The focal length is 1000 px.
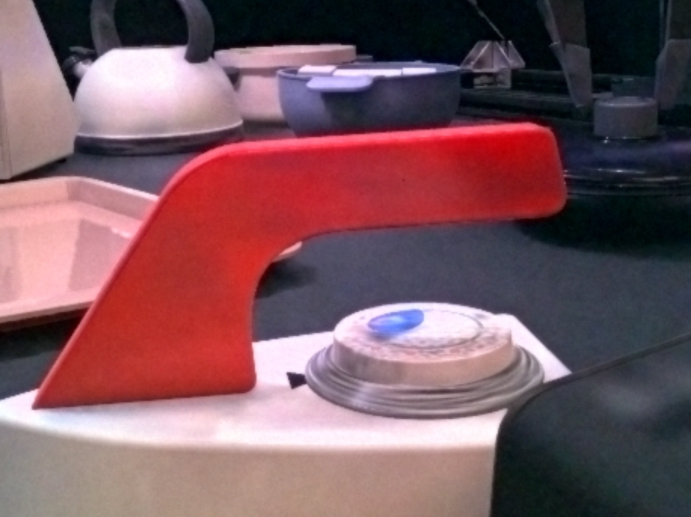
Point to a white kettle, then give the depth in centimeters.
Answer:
(128, 97), 65.7 centimeters

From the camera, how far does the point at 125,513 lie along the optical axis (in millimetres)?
176

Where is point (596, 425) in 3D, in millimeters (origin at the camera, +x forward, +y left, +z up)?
(123, -30, -20)

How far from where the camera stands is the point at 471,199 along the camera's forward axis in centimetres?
19.0

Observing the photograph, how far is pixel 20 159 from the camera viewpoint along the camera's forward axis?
0.576m

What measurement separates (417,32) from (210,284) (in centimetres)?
86.6

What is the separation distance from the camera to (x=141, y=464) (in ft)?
0.576

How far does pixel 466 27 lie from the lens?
104.6 centimetres

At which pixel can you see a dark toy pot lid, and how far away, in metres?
[652, 162], 0.386 metres

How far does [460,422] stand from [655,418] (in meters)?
0.057

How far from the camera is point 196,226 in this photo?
184 mm

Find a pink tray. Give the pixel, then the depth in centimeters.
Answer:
(20, 279), 36.7 centimeters

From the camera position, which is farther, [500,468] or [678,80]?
[678,80]

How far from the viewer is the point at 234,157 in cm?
18.1

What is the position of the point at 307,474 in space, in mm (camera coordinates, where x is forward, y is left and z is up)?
(172, 7, -37)

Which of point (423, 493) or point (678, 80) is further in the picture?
point (678, 80)

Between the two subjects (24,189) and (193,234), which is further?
(24,189)

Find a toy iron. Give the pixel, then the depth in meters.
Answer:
[308,498], 0.172 meters

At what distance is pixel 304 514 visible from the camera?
6.78 inches

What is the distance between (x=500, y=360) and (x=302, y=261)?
208 mm

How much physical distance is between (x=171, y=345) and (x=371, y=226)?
0.044m
